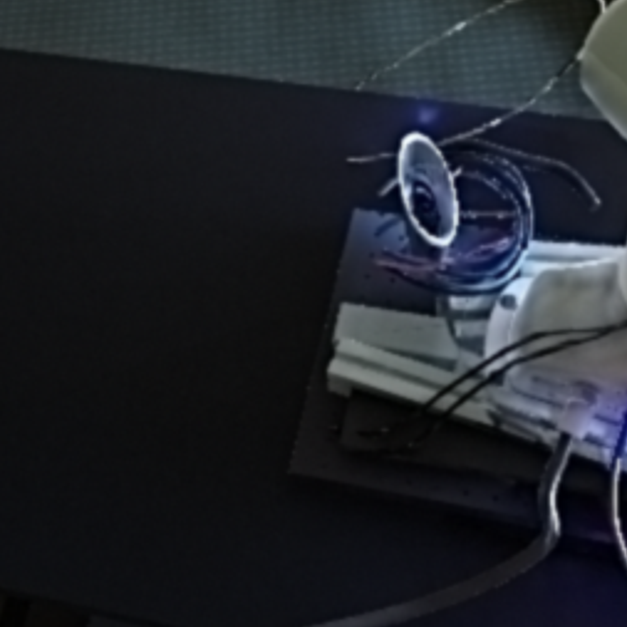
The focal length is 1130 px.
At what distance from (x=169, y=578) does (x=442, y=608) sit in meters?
0.235

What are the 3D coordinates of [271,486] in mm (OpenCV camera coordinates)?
(-38, 156, 1042)

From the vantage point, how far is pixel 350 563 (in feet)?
3.287

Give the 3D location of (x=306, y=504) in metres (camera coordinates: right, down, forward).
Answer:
(-0.007, 0.169, 1.032)

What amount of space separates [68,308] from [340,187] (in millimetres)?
313

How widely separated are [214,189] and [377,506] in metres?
0.396

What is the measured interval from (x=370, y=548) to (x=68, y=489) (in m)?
0.281

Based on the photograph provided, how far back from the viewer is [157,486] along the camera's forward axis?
41.30 inches

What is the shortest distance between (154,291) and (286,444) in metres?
0.220

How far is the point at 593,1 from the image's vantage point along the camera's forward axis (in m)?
2.339

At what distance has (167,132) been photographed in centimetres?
126.5

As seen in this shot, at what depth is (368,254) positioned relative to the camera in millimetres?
1139

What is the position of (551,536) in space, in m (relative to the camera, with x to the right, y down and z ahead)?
(0.187, 0.174, 0.916)

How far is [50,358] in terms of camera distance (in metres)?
1.125

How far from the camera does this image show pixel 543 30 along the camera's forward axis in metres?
2.305

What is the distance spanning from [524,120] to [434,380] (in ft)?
1.223

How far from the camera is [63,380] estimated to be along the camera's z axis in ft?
3.646

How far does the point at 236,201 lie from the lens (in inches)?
47.58
